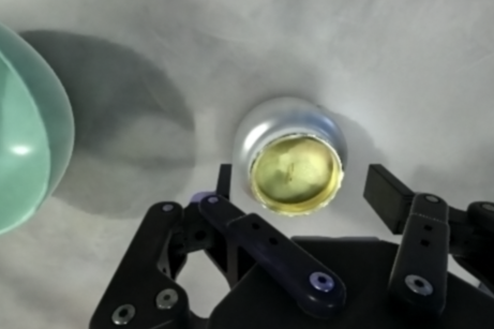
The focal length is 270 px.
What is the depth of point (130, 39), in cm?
19.6
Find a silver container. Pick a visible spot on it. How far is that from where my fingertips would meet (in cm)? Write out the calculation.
Where the fingertips would meet: pixel (297, 171), depth ≈ 16.9 cm
Silver container: pixel (288, 151), depth ≈ 17.7 cm
Forward = object depth − fingertip depth = 17.7 − 16.9 = 0.8 cm
Right of the fingertips ≈ -0.3 cm
Down from the fingertips ≈ -1.3 cm
Distance = √(forward² + right² + down²) = √(0.8² + (-0.3)² + (-1.3)²) = 1.6 cm
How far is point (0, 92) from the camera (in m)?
0.210
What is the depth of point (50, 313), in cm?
31.3
